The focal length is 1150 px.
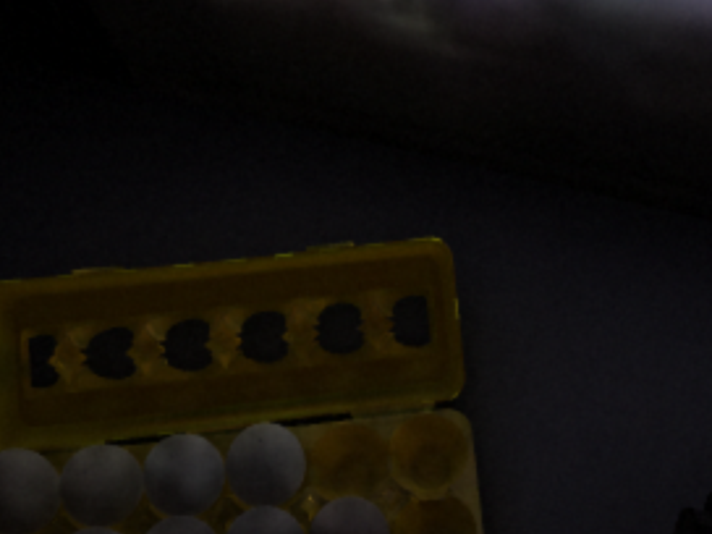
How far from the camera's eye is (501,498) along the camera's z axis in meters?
0.654

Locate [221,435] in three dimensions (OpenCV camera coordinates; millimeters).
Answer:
(-72, 91, 665)

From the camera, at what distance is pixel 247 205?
77.4cm

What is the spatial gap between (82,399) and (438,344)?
20.8 cm

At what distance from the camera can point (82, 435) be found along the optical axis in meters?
0.683

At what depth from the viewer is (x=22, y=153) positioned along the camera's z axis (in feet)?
2.682

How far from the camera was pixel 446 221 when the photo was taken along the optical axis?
2.459 feet

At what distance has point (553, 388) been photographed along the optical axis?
2.238 feet

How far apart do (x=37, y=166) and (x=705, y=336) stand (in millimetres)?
456

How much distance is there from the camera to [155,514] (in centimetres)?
64.8

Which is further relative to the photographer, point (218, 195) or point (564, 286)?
point (218, 195)

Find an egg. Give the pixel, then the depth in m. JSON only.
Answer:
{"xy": [184, 472], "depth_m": 0.622}

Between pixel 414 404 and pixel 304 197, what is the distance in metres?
0.181

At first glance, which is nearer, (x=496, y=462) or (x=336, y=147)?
(x=496, y=462)

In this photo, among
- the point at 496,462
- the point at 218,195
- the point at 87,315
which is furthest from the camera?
the point at 218,195

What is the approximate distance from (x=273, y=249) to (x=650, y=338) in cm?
24.5

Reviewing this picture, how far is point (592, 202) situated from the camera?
2.439 ft

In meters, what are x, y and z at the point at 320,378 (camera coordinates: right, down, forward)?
(-0.019, 0.064, 0.696)
